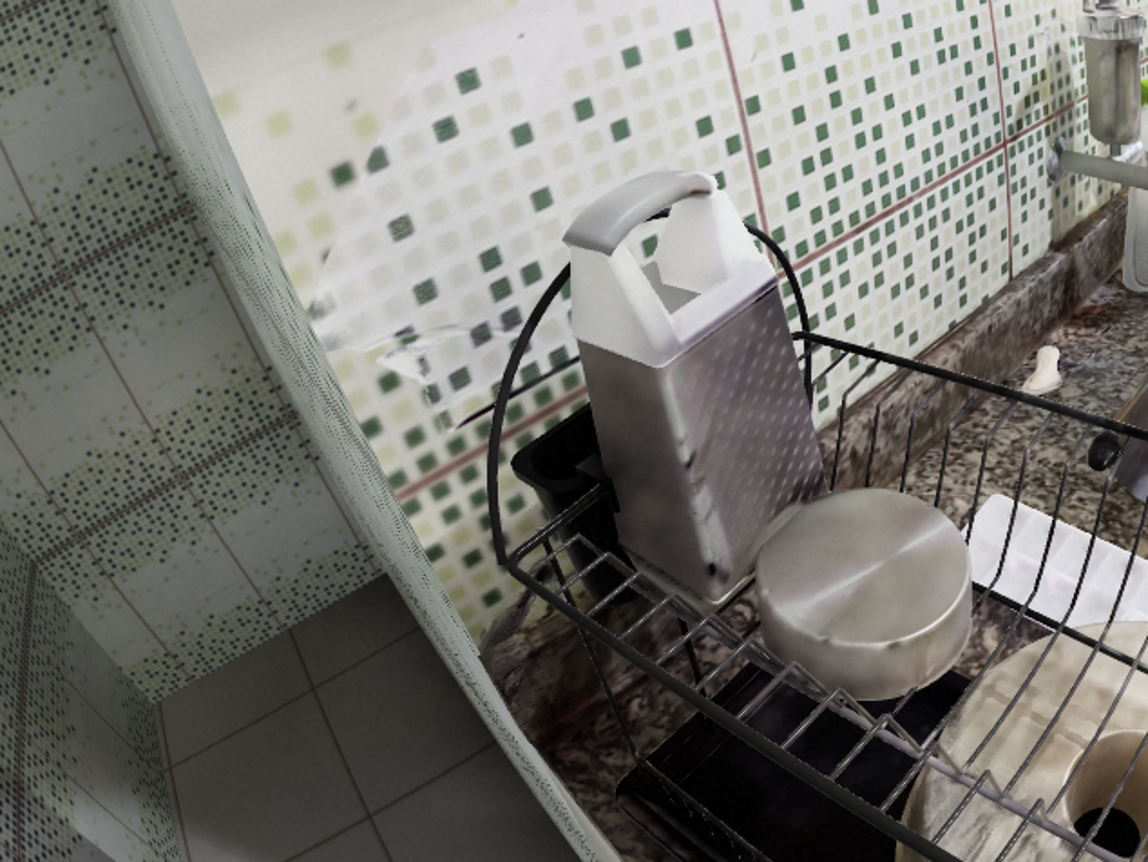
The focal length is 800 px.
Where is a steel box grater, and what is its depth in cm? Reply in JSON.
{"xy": [661, 401], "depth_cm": 28.6}
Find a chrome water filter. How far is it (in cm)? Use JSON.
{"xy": [1109, 57], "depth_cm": 54.4}
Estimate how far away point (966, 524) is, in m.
0.567
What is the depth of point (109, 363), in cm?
164.1
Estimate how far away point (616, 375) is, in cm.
30.3
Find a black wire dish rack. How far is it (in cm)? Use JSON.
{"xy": [1105, 446], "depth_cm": 27.5}
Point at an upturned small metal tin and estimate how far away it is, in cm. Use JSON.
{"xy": [826, 611], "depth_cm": 29.0}
